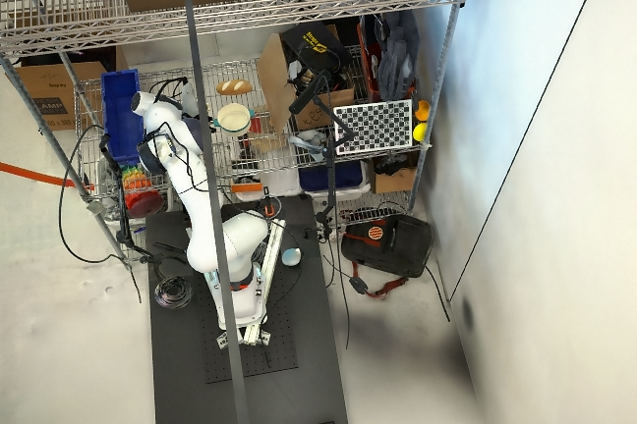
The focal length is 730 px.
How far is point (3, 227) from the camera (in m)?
3.388
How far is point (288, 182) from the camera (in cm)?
326.0
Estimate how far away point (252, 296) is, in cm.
238.7
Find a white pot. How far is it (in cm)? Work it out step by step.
Pixel: (235, 115)
Opposite edges: (218, 113), (249, 126)
Apparent size = √((249 - 218)² + (126 - 113)²) = 34 px
Physical size ≈ 13.2 cm
Distance from the camera = focal length · physical size / apparent size = 730 · 13.2 / 34 = 283.4 cm
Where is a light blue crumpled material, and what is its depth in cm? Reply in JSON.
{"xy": [315, 133], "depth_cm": 287.9}
